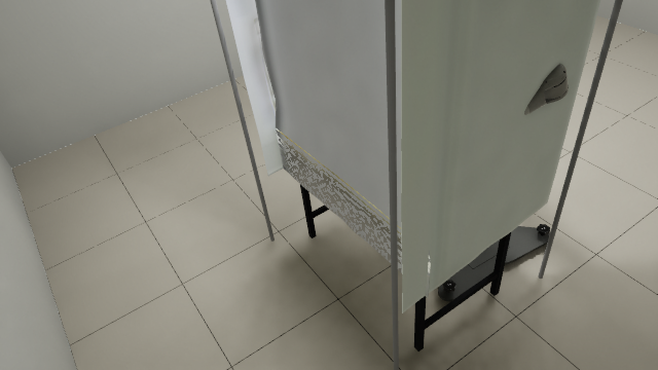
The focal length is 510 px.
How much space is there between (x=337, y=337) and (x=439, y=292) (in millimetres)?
537

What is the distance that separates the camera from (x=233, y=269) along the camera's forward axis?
2.77 meters

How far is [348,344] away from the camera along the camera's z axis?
7.763 ft

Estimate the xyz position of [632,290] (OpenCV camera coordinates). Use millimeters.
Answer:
(1451, 503, 2438)

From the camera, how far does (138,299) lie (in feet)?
8.79

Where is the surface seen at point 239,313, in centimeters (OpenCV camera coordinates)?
(-45.0, 64.5, 255.2)

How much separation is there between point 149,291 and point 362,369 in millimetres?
1217

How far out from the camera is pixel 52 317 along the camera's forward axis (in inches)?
97.74

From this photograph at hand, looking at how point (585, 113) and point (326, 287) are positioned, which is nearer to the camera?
point (585, 113)

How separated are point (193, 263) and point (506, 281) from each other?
1.66 meters

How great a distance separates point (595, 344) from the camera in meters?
2.25

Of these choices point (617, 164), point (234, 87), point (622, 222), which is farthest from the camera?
point (617, 164)

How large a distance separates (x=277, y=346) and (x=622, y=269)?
1738mm

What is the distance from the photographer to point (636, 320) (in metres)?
2.32

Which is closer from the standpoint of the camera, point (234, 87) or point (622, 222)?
point (234, 87)

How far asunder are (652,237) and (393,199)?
76.29 inches

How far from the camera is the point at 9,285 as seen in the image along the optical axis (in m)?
2.02

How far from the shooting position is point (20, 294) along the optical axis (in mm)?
2101

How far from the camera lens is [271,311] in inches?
100.11

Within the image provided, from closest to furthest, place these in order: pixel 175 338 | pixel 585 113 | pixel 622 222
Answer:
pixel 585 113 → pixel 175 338 → pixel 622 222

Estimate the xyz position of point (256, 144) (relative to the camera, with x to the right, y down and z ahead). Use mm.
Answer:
(-513, -288, 3614)

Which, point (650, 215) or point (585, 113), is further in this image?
point (650, 215)

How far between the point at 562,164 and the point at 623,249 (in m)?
0.70
